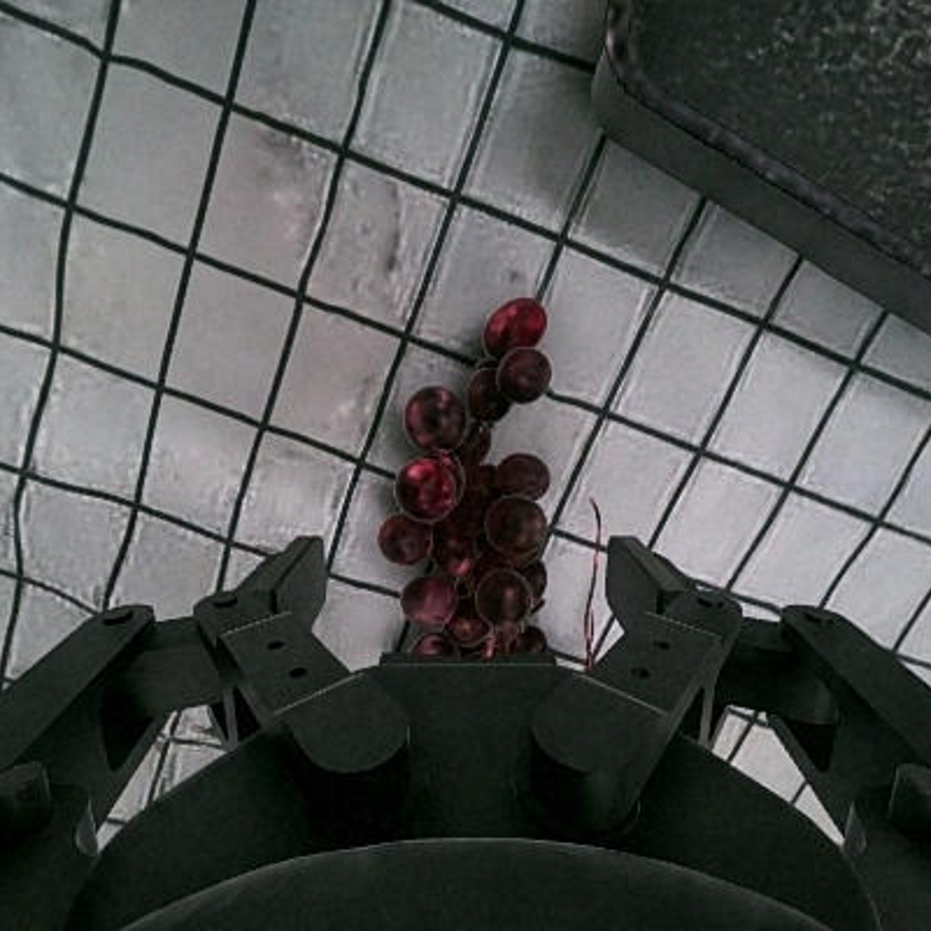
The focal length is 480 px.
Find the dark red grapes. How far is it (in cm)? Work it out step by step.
Pixel: (436, 492)
Opposite edges: (398, 474), (551, 478)
Size in pixels = √((551 - 398)² + (478 - 474)²) = 153 px
Real size ≈ 4.8 cm
Depth = focal length · real size / size in pixels = 480 · 4.8 / 153 = 15.1 cm
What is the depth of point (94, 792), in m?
0.077
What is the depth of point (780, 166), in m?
0.124
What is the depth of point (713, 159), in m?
0.134
